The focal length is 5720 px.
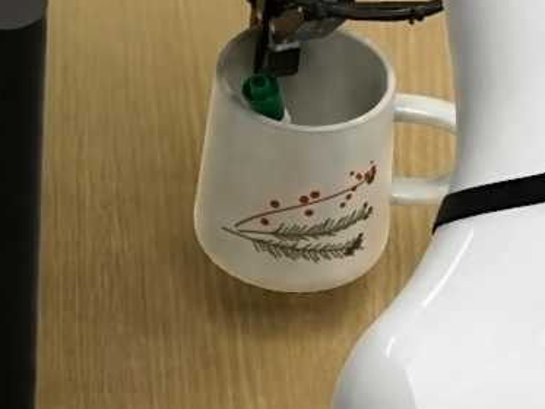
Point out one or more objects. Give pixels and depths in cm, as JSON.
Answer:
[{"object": "white mug", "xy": [252, 183], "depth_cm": 280.4}]

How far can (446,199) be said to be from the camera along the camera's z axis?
6.816 ft

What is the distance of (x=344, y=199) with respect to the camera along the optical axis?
9.215 feet

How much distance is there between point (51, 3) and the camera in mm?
3054

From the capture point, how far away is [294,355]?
9.386ft

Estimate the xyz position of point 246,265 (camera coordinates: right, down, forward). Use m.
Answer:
(-0.013, 0.030, 2.834)

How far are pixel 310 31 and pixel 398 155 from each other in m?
0.21

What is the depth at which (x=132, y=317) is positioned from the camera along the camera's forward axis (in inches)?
113.24

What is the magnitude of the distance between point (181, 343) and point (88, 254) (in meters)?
0.08

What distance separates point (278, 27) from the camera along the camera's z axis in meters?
2.79

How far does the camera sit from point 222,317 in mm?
2879

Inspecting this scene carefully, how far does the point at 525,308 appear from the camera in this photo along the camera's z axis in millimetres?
2026

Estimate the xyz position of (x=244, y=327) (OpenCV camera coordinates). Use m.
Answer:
(-0.014, 0.062, 2.874)
